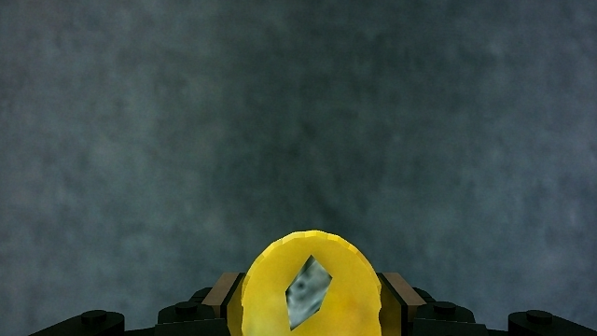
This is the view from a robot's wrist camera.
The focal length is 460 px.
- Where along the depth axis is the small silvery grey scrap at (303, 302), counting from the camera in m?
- It's about 0.151 metres away.
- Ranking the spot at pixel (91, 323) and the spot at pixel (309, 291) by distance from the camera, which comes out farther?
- Probably the spot at pixel (309, 291).
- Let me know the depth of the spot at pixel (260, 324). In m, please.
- 0.148 metres or so.
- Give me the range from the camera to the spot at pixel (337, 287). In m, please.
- The spot at pixel (337, 287) sits about 0.155 metres away.
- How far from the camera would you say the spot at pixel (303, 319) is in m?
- Around 0.154 metres.
